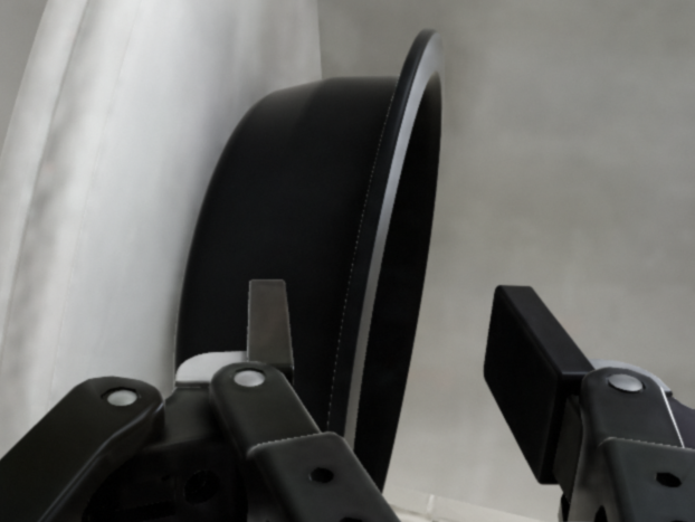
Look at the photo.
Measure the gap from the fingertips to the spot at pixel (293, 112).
3.4 inches

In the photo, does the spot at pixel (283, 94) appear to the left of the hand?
Yes

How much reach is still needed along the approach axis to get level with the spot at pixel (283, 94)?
3.9 inches

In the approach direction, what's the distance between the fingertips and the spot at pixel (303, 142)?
2.6 inches

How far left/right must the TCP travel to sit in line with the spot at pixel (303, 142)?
Left 0.5 inches

